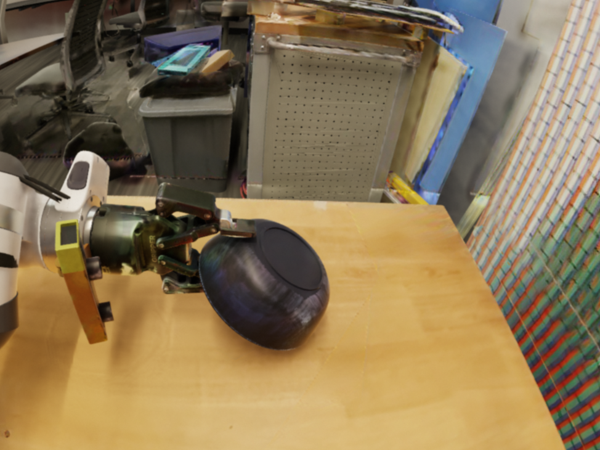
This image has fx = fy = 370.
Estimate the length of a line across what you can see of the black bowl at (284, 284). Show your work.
Actual size ≈ 15.1 cm
Opposite edges: (218, 234), (314, 330)
Apparent size = sqrt((314 - 218)^2 + (330 - 234)^2) = 136 px
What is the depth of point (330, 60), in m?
1.023
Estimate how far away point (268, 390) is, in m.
0.381
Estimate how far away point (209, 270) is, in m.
0.371
